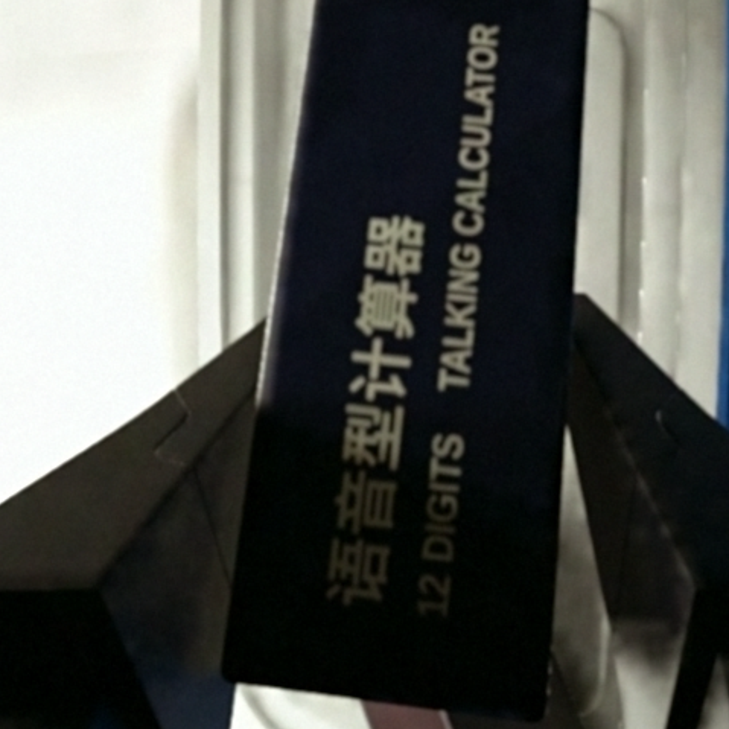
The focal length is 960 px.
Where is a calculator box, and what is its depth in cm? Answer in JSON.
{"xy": [382, 510], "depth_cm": 11.7}
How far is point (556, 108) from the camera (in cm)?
12.9
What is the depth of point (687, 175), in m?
0.292
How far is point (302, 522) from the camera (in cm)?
11.7
